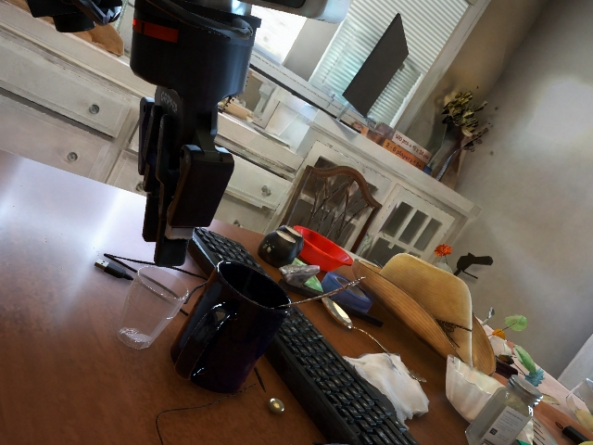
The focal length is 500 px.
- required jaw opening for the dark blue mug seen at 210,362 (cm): 8
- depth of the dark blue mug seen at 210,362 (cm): 45
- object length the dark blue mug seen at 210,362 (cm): 12
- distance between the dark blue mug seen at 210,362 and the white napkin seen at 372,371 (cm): 27
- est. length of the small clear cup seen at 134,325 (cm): 7
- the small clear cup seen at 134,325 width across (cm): 5
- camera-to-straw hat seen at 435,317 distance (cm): 89
